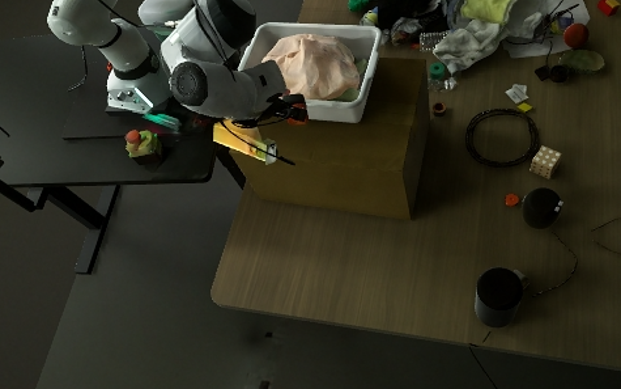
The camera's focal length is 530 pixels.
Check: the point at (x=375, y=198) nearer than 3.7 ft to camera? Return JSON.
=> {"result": false}
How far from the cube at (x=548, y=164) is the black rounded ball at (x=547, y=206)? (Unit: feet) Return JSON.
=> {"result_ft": 0.5}
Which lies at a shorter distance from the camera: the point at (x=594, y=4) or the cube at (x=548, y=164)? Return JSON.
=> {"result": "cube at (x=548, y=164)"}
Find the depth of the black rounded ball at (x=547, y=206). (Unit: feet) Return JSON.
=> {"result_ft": 4.3}
